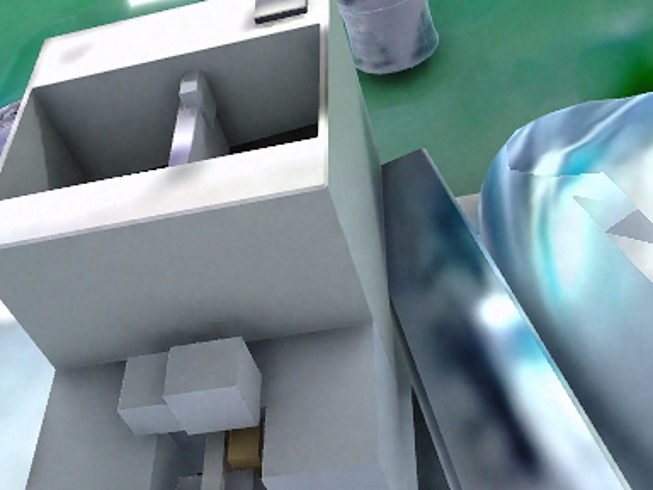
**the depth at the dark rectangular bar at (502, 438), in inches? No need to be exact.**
12 inches

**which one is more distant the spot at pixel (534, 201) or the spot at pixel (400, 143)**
the spot at pixel (400, 143)

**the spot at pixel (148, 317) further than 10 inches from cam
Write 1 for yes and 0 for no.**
1

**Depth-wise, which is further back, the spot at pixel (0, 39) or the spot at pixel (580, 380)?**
the spot at pixel (0, 39)

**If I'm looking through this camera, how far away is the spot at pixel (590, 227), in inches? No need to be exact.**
12 inches

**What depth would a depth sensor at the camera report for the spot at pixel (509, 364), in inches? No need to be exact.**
13 inches

